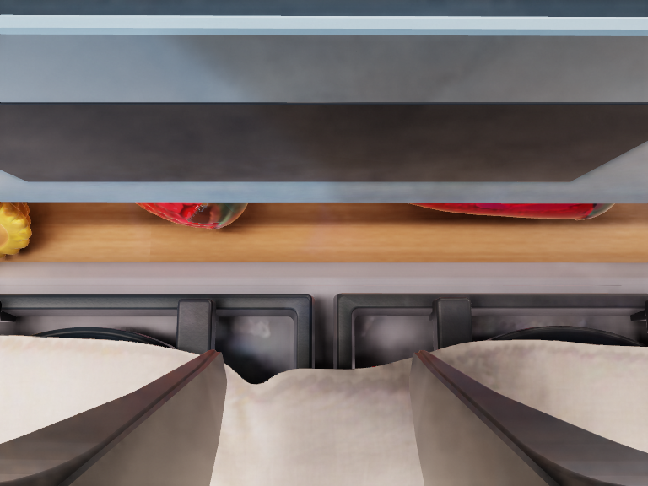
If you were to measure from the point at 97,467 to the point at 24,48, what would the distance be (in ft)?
0.152

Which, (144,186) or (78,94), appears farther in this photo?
(144,186)

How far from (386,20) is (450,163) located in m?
0.057

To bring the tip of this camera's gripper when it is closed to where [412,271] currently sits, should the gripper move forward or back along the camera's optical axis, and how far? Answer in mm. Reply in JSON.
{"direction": "forward", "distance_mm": 72}

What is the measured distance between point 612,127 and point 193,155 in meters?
0.071

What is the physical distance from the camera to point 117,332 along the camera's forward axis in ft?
0.585

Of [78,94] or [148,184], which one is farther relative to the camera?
[148,184]

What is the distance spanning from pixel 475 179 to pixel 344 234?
8.8 cm

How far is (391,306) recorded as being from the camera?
18.4cm

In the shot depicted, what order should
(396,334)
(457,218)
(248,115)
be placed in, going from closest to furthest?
1. (248,115)
2. (396,334)
3. (457,218)

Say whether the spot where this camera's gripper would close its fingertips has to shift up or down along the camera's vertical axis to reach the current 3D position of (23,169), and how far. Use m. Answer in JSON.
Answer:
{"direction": "up", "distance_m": 0.041}

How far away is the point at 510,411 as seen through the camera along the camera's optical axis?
0.080 metres

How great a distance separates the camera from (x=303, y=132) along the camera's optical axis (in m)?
0.096

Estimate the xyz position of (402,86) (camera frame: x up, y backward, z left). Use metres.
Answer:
(0.020, -0.077, -0.010)

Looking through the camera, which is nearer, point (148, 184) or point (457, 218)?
point (148, 184)

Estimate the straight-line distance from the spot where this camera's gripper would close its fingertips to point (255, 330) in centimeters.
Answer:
6.8

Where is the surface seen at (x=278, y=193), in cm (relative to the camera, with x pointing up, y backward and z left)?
(1.2, -14.8, 1.1)

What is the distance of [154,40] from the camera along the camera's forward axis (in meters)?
0.064

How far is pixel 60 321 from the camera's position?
19.5cm

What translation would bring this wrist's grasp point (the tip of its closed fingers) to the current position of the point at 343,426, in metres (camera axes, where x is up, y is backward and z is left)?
(-0.023, -0.030, -0.007)

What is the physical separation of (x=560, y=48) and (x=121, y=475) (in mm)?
70

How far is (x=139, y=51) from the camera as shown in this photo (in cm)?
6.7

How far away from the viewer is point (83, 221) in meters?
0.214

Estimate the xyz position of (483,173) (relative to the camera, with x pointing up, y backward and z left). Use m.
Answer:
(0.014, -0.124, -0.033)

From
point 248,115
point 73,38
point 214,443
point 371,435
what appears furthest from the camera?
point 371,435

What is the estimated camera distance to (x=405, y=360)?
166 millimetres

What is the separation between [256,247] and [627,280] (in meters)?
0.126
